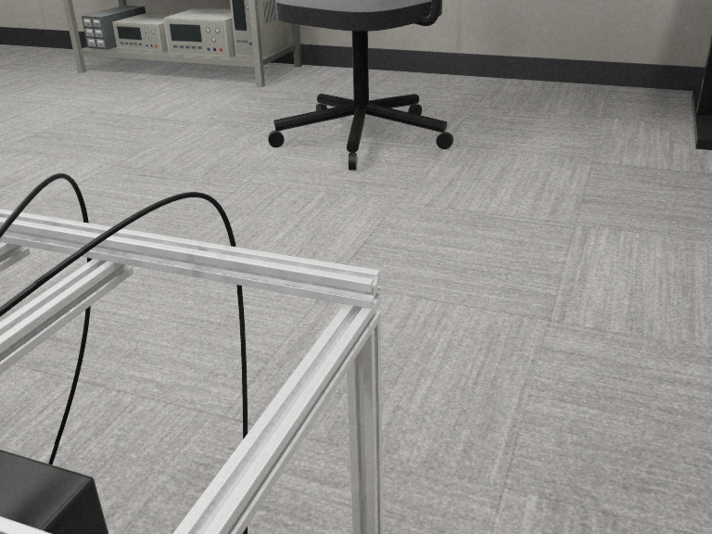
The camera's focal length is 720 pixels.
Please report the distance between the lens and point (x=315, y=375). Give it in meters. -> approximately 0.42 m
What distance separates point (x=426, y=266) from point (x=33, y=532) in meters? -> approximately 1.48 m
How far from the camera would you say point (x=194, y=392) is in meters? -> approximately 1.34 m
what depth is point (x=63, y=404) at
Give it in meters. -> approximately 1.32 m
